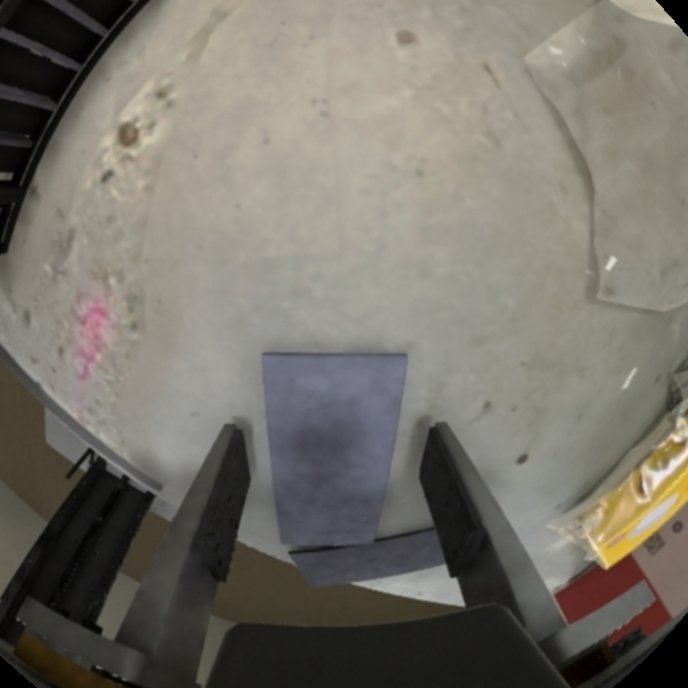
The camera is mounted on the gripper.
Which is farther away in this picture, pixel <34, 121> or pixel <357, 569>?
Options: pixel <34, 121> | pixel <357, 569>

pixel <357, 569>

depth from camera for the small clear plastic bag @ <675, 397>
Options: 12.5 cm | 2.9 cm | 6.1 cm

12.5 cm

The yellow box @ <629, 496> — depth?
Options: 13.6 cm | 6.2 cm | 29.6 cm | 2.9 cm

13.6 cm

Say whether pixel <294, 356> is located less than 20 cm from the camera that shot this.
Options: Yes | No

Yes

